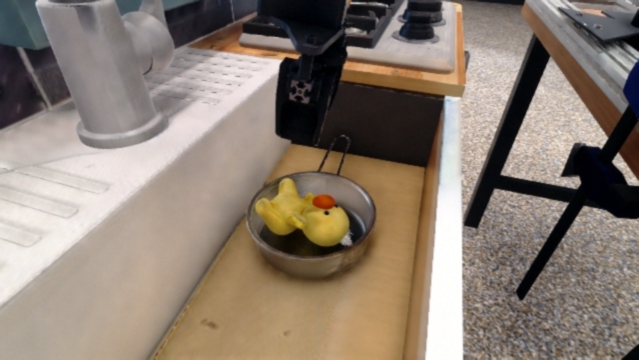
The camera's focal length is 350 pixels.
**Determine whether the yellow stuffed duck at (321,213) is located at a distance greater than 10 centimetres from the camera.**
Yes

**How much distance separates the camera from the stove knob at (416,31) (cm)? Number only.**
35.3

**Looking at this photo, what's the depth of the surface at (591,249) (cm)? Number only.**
87.2

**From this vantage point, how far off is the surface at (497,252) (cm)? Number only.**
85.5

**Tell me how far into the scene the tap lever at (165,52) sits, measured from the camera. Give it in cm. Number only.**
22.1

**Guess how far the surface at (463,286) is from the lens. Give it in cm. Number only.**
77.2

